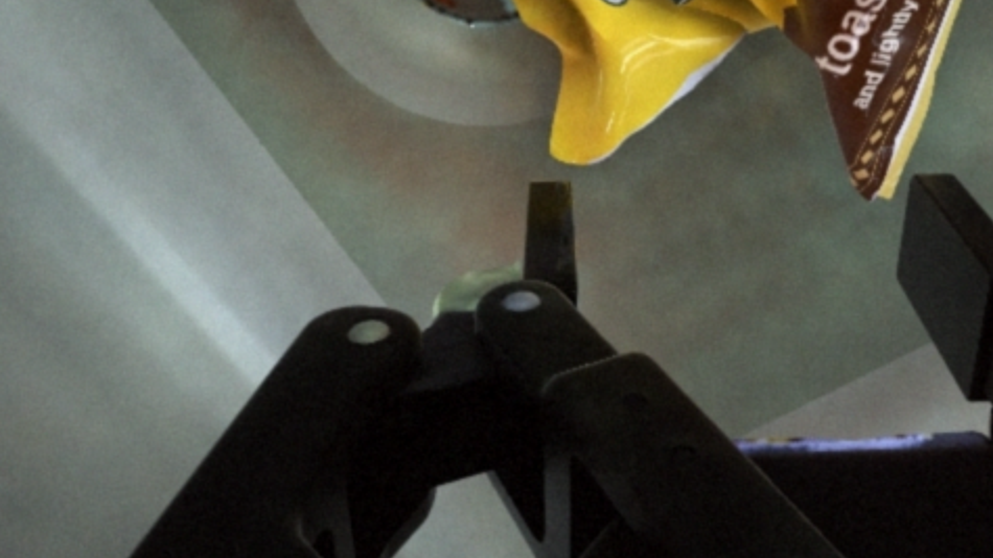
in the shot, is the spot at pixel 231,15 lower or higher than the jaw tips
higher
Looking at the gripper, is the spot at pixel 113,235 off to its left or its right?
left
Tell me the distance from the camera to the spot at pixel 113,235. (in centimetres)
about 22.9 cm
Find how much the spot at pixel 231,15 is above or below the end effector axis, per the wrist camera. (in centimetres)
1.9 cm up
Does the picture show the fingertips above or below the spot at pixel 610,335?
above
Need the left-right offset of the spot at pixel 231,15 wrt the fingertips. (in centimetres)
10.6 cm to the left
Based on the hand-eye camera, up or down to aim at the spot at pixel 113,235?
down
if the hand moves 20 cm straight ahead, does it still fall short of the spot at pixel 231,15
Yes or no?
no
